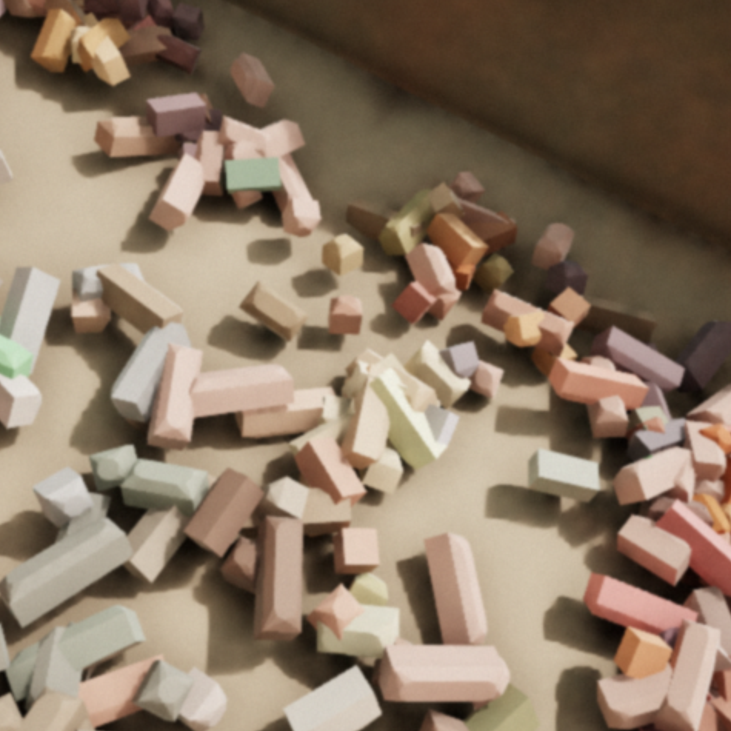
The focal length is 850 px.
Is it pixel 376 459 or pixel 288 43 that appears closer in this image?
pixel 376 459

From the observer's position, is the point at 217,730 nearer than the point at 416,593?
Yes

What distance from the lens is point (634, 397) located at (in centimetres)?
17.4

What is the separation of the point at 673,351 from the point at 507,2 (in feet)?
0.30

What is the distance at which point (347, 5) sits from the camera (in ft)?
0.75

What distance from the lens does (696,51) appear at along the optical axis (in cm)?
19.6

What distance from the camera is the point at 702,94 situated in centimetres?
20.1

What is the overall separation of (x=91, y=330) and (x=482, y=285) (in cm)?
8.7

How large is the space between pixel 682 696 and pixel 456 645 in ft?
0.12

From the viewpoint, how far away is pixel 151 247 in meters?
0.19

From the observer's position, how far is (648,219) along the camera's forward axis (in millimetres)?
225

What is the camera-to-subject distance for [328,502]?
0.486 feet

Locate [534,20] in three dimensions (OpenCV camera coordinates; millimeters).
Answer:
(41, -83, 207)

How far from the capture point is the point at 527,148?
23.1 centimetres

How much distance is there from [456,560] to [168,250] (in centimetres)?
9.3

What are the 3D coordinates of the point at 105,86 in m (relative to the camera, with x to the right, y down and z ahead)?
(-0.065, -0.069, 0.213)
